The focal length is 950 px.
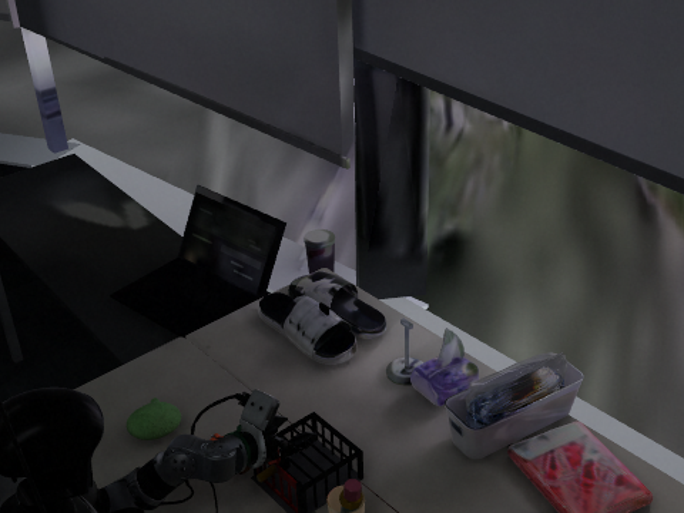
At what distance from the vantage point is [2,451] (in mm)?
1079

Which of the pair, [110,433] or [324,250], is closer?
[110,433]

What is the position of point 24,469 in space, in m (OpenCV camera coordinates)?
(-0.359, 0.241, 1.074)

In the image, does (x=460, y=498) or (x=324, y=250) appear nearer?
(x=460, y=498)

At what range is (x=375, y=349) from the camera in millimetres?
2000

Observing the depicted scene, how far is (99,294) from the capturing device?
246.3cm

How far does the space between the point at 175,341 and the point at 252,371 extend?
20.6 centimetres

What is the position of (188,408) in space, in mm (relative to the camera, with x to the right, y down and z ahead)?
(-302, 299, 1867)

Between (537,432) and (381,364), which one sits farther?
(381,364)

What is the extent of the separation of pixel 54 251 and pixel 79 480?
160.7cm

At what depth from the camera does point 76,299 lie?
244.5 centimetres

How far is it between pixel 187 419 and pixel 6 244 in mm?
1132

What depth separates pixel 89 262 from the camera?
2593 millimetres

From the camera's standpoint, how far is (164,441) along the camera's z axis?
70.54 inches

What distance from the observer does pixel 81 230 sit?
8.998 feet

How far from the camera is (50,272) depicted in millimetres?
2557

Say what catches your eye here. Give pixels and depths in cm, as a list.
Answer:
- white basket (509, 431): 171.5 cm
- stand (395, 371): 192.8 cm
- red package (570, 468): 165.7 cm
- green plush toy (167, 419): 178.4 cm
- purple tissue pack (441, 375): 181.5 cm

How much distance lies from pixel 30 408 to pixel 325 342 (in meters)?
0.934
